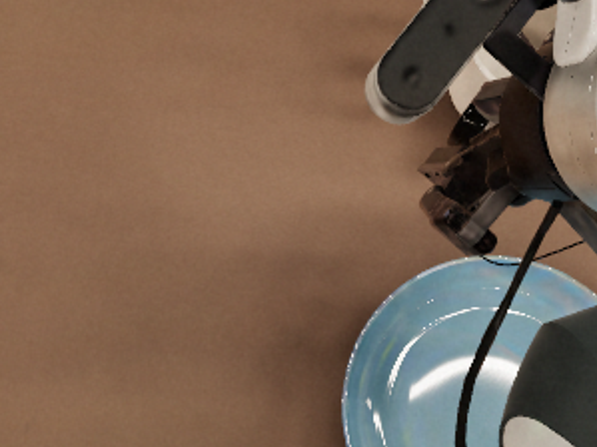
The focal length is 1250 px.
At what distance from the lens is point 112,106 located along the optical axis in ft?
2.754

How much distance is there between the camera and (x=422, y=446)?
77.6cm

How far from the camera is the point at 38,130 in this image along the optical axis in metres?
0.831

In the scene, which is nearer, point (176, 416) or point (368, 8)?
point (176, 416)

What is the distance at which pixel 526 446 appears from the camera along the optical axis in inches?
14.75

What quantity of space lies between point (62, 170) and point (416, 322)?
0.823ft

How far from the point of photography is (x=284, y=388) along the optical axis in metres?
0.796

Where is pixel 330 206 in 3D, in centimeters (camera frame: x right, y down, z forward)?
(2.1, -1.1, 83.2)

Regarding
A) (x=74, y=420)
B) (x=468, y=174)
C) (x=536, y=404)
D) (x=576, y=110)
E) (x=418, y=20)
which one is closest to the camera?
(x=536, y=404)

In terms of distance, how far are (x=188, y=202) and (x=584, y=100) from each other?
1.370 ft

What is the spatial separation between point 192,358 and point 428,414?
153 millimetres

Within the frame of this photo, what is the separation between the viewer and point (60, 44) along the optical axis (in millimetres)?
849

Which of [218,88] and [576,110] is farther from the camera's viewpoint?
[218,88]

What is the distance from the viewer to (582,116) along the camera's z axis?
0.449 metres

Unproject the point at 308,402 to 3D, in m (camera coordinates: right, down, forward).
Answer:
(0.006, 0.113, 0.794)

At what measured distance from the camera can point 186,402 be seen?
789 millimetres

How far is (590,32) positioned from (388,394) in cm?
38.1

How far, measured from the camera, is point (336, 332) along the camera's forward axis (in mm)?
808

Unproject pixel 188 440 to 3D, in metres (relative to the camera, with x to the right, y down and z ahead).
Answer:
(-0.068, 0.135, 0.782)

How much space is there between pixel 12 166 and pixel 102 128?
64 millimetres

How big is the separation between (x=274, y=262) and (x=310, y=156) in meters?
0.077

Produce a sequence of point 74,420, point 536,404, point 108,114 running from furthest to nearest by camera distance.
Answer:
point 108,114 → point 74,420 → point 536,404

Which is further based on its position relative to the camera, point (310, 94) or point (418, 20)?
point (310, 94)
